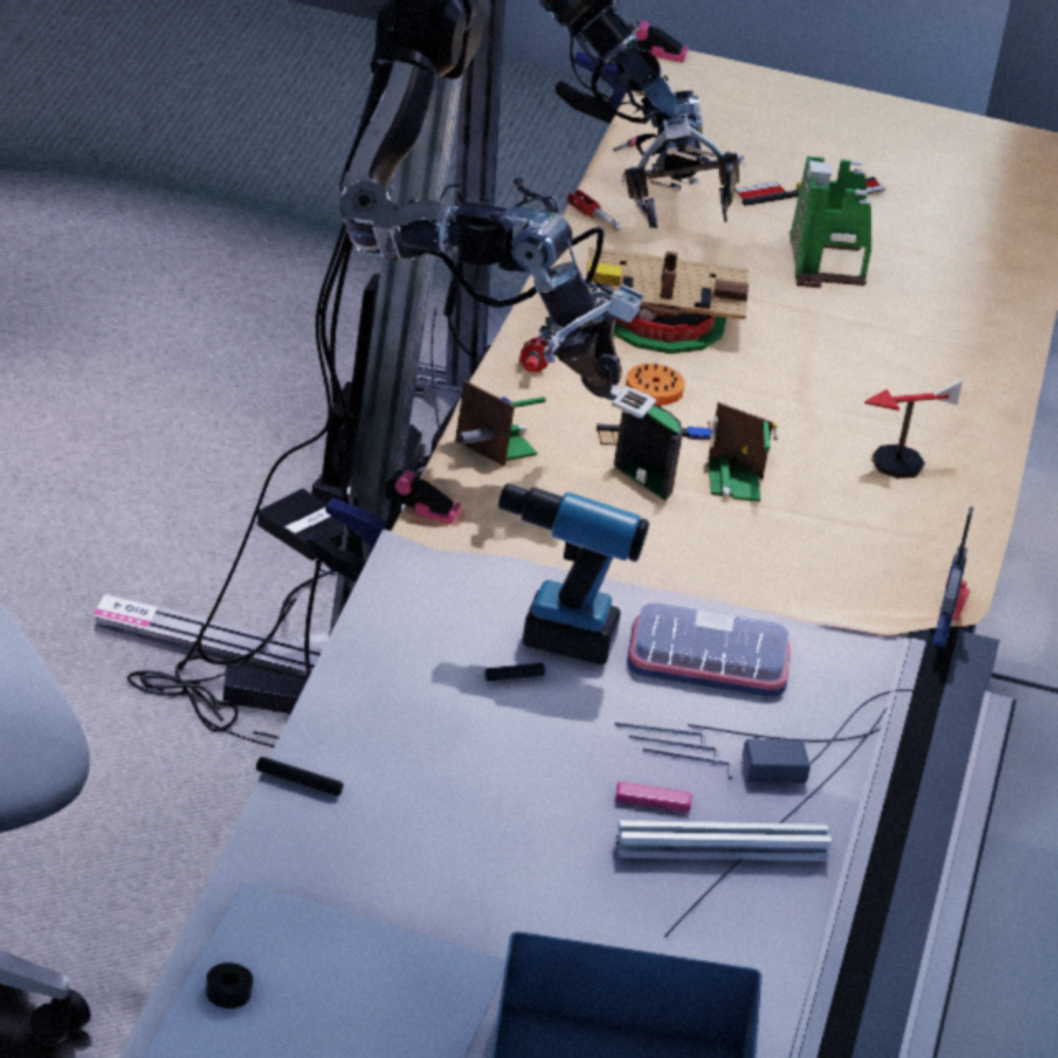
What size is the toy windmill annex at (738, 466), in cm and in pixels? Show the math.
Actual size ≈ 10.7 cm
Opposite edges: (732, 497), (749, 413)
Apparent size = √((749 − 732)² + (497 − 413)²) = 86 px
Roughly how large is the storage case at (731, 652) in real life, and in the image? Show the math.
Actual size ≈ 19.1 cm
Opposite edges: (630, 635), (789, 662)
Apparent size = √((789 − 630)² + (662 − 635)²) = 161 px
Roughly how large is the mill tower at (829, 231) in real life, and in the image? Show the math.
Actual size ≈ 16.2 cm
Opposite edges: (829, 167), (829, 282)
Apparent size = 282 − 167 = 115 px
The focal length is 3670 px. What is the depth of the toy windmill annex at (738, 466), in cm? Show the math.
Distance from the camera = focal length × actual size ÷ apparent size = 3670 × 10.7 ÷ 86 = 456.6 cm
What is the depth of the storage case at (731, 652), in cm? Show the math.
Distance from the camera = focal length × actual size ÷ apparent size = 3670 × 19.1 ÷ 161 = 435.4 cm
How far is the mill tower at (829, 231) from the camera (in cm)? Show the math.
Distance from the camera = focal length × actual size ÷ apparent size = 3670 × 16.2 ÷ 115 = 517.0 cm
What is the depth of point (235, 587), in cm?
550.5
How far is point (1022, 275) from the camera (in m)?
5.122
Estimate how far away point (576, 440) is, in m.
4.666
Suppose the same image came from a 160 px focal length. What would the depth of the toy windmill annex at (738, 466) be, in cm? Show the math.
Distance from the camera = focal length × actual size ÷ apparent size = 160 × 10.7 ÷ 86 = 19.9 cm
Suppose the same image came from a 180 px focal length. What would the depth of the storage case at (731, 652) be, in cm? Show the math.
Distance from the camera = focal length × actual size ÷ apparent size = 180 × 19.1 ÷ 161 = 21.4 cm
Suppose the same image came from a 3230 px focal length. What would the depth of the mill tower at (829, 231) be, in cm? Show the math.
Distance from the camera = focal length × actual size ÷ apparent size = 3230 × 16.2 ÷ 115 = 455.0 cm
